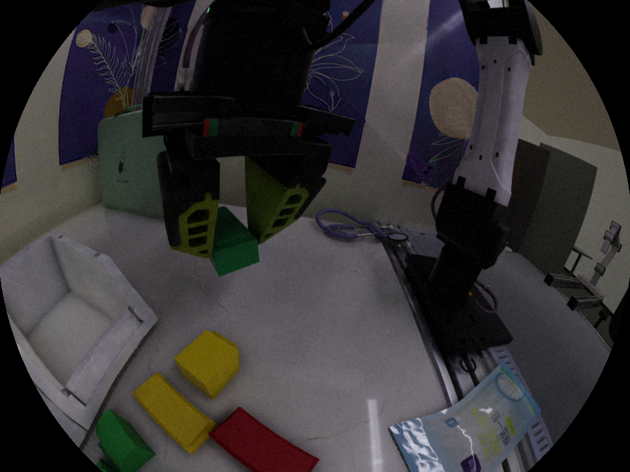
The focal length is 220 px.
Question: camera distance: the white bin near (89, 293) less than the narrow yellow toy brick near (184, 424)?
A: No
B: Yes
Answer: A

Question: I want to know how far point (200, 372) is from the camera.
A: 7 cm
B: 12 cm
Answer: B

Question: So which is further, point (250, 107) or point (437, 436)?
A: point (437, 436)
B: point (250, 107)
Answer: A

